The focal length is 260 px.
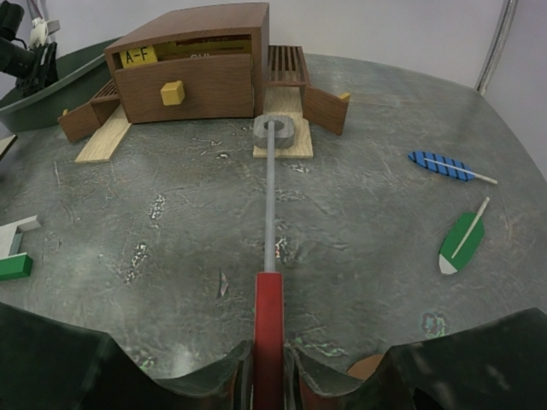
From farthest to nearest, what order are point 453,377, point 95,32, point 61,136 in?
1. point 95,32
2. point 61,136
3. point 453,377

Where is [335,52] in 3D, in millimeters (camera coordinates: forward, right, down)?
(494, 138, -340)

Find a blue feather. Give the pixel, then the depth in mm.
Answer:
[458, 172], 244 mm

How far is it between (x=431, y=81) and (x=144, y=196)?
0.55 m

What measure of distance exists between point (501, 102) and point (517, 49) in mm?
132

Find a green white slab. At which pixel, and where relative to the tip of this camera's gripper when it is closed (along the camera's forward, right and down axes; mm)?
(13,266), offset (43, -252, 0)

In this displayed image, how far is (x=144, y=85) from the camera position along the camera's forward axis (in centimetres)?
25.0

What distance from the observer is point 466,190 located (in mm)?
232

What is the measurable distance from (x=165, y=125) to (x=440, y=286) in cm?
34.4

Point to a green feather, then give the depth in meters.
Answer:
(470, 228), 0.195 meters

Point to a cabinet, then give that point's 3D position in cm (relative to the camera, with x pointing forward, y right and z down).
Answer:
[207,91], at (26.2, -7.4, -12.6)

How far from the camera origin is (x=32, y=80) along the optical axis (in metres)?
0.28

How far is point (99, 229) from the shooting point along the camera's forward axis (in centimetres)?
20.0

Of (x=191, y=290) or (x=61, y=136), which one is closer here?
(x=191, y=290)

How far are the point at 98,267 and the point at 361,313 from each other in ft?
0.68

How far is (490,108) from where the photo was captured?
38.4cm

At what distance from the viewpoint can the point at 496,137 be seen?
12.27 inches

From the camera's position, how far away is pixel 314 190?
22.9 centimetres

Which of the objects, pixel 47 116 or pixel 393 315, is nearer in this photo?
pixel 393 315

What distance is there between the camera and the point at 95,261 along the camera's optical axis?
18.0 cm

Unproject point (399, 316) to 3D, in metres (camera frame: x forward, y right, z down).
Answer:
(0.157, 0.090, 0.079)
